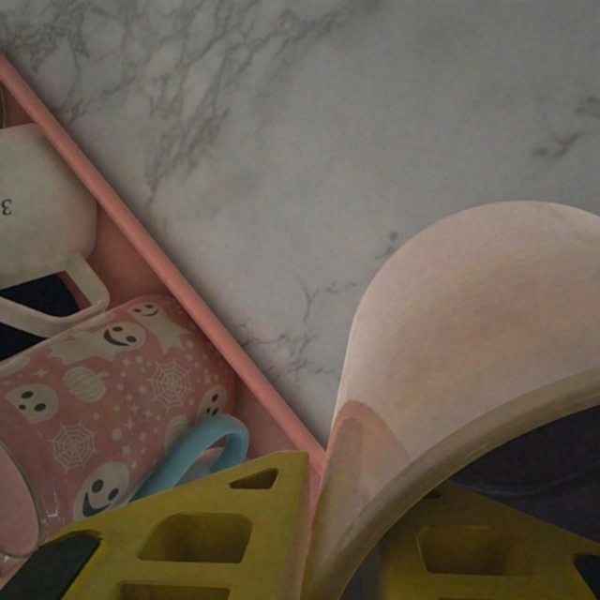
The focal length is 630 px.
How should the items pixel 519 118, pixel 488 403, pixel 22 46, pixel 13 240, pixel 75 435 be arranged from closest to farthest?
pixel 488 403 < pixel 519 118 < pixel 75 435 < pixel 13 240 < pixel 22 46

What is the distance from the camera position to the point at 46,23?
0.33m

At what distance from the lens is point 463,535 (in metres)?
0.07

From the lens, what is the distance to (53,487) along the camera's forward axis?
245 millimetres

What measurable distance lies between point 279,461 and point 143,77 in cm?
26.2

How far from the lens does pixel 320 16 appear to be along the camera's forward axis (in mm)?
248

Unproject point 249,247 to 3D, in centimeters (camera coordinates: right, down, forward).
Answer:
(-2.4, -2.6, 30.5)

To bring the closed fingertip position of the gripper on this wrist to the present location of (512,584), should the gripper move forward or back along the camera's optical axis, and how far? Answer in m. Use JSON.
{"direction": "back", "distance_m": 0.039}

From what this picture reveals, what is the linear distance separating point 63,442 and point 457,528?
0.21 m

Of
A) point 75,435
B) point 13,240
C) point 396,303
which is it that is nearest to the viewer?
point 396,303

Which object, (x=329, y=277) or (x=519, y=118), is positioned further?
(x=329, y=277)

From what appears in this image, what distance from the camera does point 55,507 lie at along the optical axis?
0.25 m

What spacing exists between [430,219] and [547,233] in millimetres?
146

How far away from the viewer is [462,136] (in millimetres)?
235

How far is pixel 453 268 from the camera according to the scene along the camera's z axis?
0.359ft

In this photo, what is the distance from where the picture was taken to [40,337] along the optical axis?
1.190ft

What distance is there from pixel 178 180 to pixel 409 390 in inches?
10.21

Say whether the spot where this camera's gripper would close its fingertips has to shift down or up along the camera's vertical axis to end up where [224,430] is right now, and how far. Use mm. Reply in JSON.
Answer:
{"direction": "down", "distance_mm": 37}

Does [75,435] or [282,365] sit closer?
[75,435]

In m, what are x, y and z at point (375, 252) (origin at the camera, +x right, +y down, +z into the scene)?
(0.032, -0.020, 0.271)

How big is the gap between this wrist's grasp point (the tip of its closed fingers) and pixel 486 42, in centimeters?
17.7

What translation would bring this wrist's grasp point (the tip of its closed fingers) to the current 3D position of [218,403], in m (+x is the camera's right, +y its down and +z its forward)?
(-0.047, 0.027, 0.227)

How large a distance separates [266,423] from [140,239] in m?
0.12

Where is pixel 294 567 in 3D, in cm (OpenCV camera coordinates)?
(-0.1, 3.2, 7.6)

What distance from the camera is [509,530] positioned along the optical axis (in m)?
0.07

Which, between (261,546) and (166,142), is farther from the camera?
(166,142)
